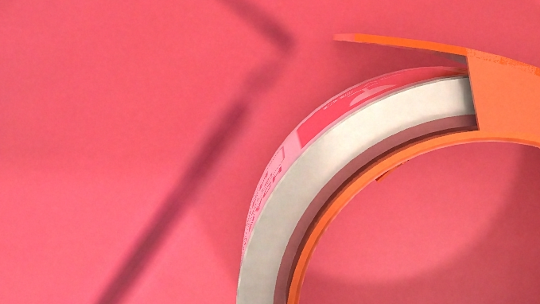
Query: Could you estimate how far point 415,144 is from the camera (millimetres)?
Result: 162
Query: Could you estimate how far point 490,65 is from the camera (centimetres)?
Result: 15.7
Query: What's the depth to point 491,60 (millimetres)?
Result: 156
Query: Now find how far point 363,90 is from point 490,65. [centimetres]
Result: 4.0
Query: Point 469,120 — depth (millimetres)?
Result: 164
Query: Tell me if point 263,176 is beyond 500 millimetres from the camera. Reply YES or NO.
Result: NO
